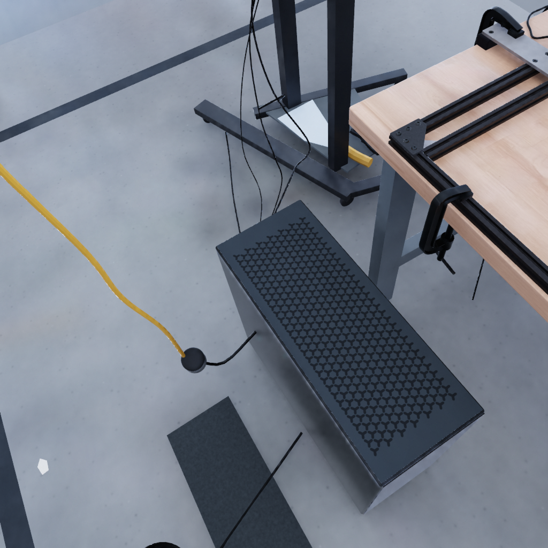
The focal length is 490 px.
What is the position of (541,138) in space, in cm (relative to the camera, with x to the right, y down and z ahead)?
(43.6, -22.0, 79.3)

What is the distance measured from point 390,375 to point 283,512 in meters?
0.629

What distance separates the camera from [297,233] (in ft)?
3.511

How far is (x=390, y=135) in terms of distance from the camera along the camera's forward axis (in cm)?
80.0

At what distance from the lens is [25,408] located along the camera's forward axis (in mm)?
1516

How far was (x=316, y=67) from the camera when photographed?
221.7 centimetres

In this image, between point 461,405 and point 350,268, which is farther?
point 350,268

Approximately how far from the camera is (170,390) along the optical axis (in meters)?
1.500

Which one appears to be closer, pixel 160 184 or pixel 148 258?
pixel 148 258

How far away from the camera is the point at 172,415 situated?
146.0 cm

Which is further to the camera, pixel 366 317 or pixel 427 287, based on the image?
pixel 427 287

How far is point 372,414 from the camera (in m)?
0.856

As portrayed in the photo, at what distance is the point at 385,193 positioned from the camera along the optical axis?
1.039 m

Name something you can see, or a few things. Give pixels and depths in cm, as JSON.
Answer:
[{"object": "computer", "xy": [342, 368], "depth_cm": 90.4}]

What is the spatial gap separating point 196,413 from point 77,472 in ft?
1.212

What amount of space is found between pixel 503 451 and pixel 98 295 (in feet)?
4.444

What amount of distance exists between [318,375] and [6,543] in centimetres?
106.3

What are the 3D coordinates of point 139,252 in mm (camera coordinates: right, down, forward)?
(-490, -79, 1780)
